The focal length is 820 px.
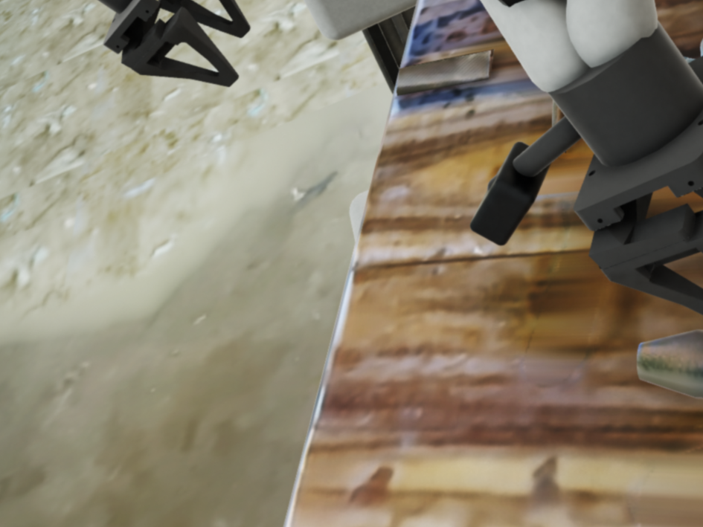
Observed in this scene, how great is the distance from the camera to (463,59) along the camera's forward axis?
74.2 centimetres

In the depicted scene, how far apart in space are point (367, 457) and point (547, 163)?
0.781 ft

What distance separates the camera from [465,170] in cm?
67.0

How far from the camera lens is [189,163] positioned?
2157 mm

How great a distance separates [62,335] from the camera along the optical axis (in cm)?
194.0

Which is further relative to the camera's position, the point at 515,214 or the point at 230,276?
the point at 230,276

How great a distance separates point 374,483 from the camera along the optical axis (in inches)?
20.99

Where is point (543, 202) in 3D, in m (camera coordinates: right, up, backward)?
(0.145, 0.046, -0.617)

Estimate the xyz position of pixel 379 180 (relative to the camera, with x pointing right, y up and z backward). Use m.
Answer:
(0.024, 0.071, -0.703)

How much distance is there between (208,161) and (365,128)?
0.443 metres

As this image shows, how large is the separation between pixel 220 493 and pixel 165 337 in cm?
43.1

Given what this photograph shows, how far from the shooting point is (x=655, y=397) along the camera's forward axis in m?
0.493

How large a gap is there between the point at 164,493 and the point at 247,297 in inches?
17.46

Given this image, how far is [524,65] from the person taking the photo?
1.260 feet

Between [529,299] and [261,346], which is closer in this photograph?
[529,299]

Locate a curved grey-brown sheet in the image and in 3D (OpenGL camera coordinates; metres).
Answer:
(463, 65), at (0.102, 0.179, -0.738)

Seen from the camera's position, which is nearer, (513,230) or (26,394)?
(513,230)

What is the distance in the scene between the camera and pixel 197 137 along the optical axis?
221.2cm
